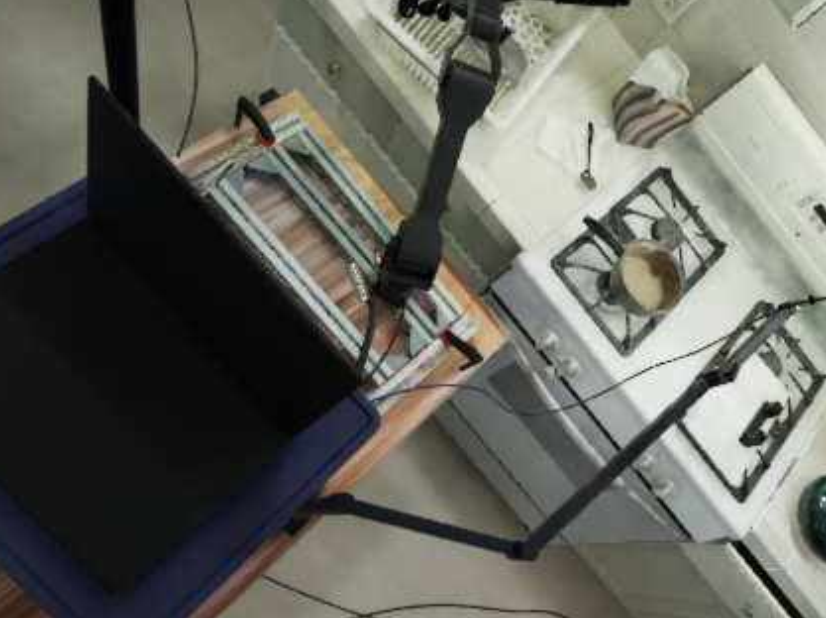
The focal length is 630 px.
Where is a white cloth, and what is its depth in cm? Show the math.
Position in the image: (569, 133)
Edge pixels: (548, 115), (611, 168)
Apparent size = √((611 - 548)² + (168 - 115)²) = 82 px
True size ≈ 18.0 cm
Distance = focal length · true size / apparent size = 630 · 18.0 / 82 = 138.3 cm
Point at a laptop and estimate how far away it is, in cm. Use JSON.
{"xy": [52, 367], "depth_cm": 73.3}
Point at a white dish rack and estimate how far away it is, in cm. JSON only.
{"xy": [506, 117], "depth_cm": 117.7}
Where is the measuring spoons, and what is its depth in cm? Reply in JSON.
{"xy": [428, 4], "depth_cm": 125.5}
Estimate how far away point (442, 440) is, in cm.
210.0
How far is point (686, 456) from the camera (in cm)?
131.0
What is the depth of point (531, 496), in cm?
182.9
